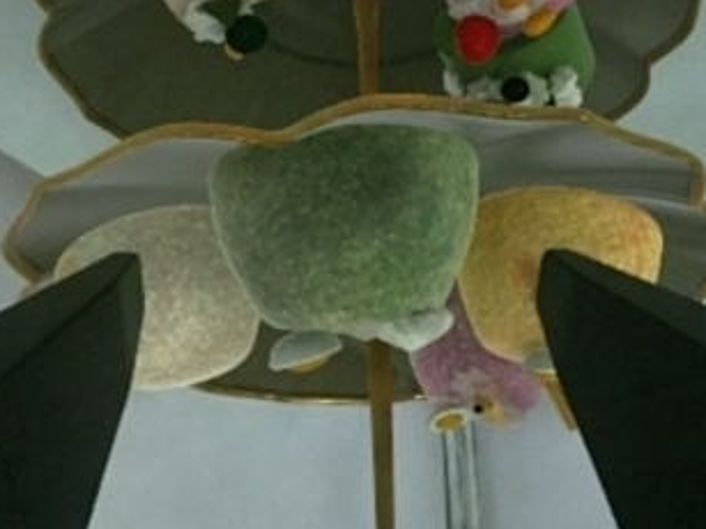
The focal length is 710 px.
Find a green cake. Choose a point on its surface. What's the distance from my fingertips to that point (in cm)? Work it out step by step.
Where the fingertips would meet: pixel (344, 284), depth ≈ 11.2 cm
Green cake: pixel (309, 247), depth ≈ 12.3 cm
Ahead = object depth - fingertip depth = 12.3 - 11.2 = 1.1 cm
Right of the fingertips ≈ -0.5 cm
Down from the fingertips ≈ -0.5 cm
Total distance = sqrt(ahead^2 + right^2 + down^2) = sqrt(1.1^2 + (-0.5)^2 + (-0.5)^2) = 1.3 cm
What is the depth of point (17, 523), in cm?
6.4
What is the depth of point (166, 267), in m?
0.161
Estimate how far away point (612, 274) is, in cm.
9.3
